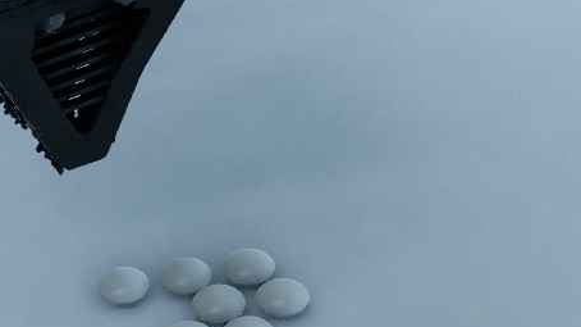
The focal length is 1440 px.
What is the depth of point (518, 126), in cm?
52.1
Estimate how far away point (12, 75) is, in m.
0.38
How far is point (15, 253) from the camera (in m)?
0.49
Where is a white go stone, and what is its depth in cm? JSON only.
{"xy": [119, 281], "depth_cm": 46.6}
